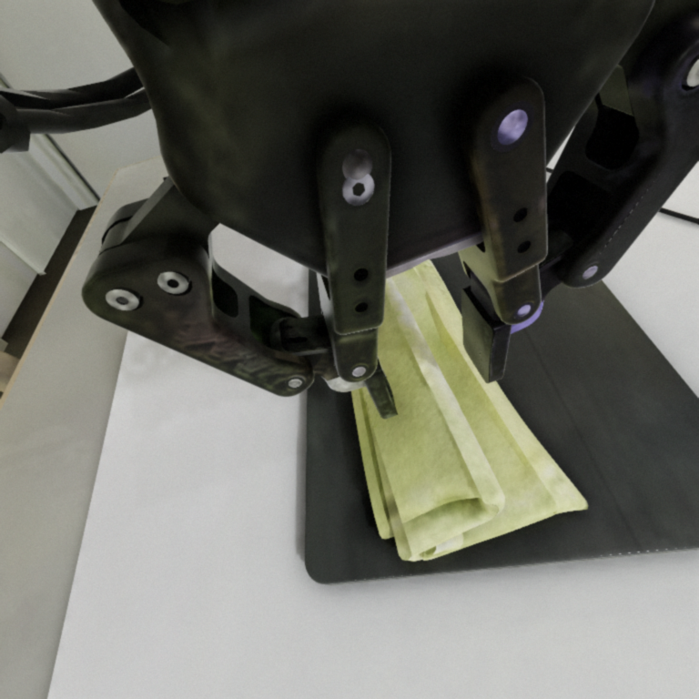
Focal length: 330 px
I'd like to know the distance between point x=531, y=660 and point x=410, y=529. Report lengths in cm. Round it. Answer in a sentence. The distance of point x=531, y=660 from point x=410, y=529 is about 8 centimeters.
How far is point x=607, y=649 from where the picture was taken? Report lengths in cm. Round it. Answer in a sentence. The camera sees point x=607, y=649 at a depth of 14 centimeters.
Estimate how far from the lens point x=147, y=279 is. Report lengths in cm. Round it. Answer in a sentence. The estimated depth of point x=147, y=279 from the camera is 6 centimeters.
